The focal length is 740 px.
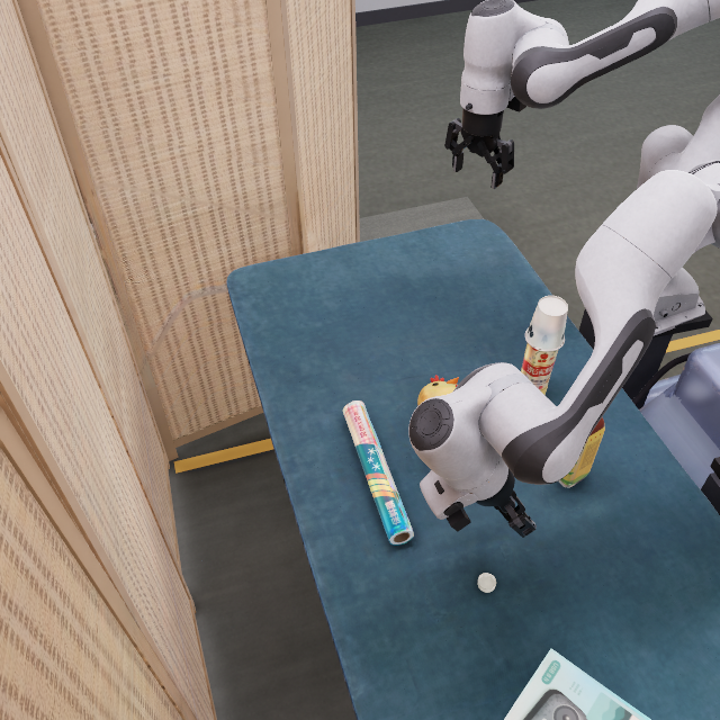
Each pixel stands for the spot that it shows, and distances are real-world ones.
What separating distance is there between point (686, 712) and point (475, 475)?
1.573ft

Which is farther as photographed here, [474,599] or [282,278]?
[282,278]

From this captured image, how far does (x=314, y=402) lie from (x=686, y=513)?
71.4cm

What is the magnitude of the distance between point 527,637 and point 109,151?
1260mm

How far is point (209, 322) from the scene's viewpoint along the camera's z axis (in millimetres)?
2026

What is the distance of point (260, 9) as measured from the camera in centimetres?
153.3

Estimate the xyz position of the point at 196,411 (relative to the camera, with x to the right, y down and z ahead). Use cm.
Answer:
(-49.2, 15.4, 222.7)

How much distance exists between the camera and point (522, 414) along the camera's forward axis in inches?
36.44

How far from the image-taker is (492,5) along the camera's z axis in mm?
1238

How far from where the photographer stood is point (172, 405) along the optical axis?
7.099 feet

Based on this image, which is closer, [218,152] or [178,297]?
[218,152]

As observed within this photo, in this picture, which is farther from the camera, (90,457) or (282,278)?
(282,278)

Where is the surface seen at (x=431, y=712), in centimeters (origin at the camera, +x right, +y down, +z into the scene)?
(10.4, 51.2, 107.5)

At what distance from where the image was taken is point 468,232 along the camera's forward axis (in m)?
1.865

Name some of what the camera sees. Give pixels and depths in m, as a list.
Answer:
- paper cup (538, 335): 1.345 m

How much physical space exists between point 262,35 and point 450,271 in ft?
2.182

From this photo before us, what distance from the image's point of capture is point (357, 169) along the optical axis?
2355 mm

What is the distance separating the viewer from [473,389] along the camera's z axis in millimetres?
968
